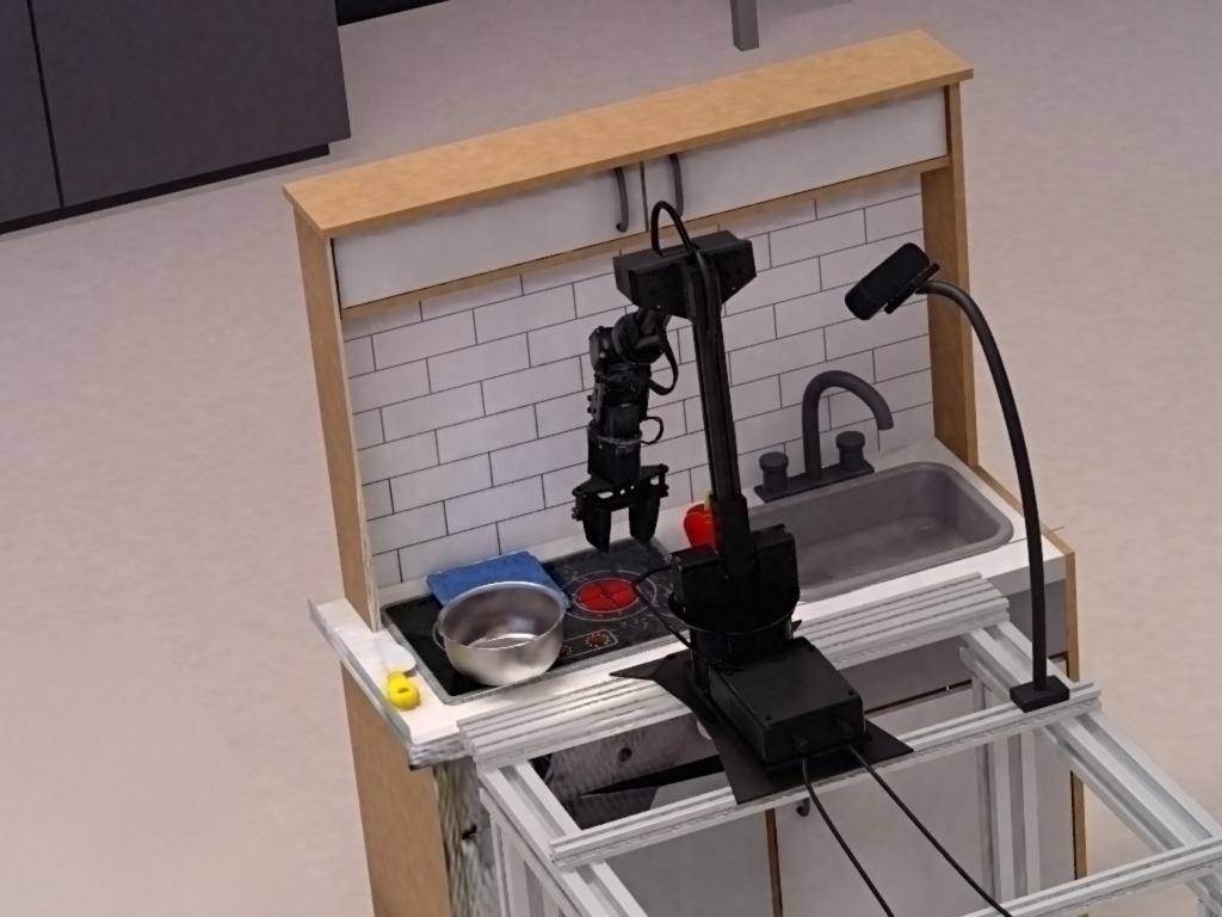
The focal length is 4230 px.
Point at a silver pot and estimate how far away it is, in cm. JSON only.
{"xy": [493, 644], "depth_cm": 380.2}
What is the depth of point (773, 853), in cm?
388.1
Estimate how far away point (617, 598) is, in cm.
385.7
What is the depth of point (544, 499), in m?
3.947
